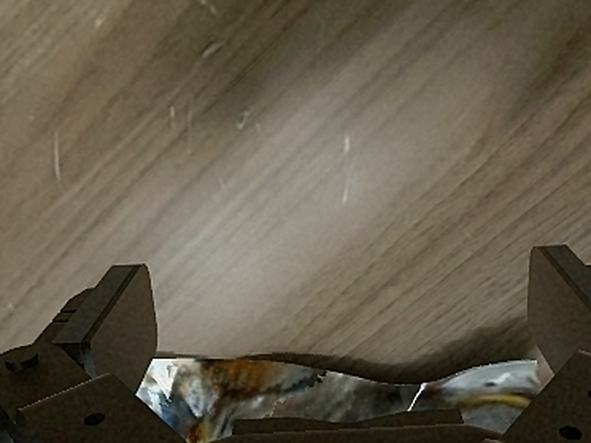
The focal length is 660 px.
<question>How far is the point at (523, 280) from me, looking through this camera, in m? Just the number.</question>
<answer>0.237</answer>
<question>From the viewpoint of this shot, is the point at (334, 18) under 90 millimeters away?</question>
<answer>no</answer>
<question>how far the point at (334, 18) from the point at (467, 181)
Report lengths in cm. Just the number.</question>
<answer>7.2</answer>
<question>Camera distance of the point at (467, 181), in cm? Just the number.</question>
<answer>22.5</answer>
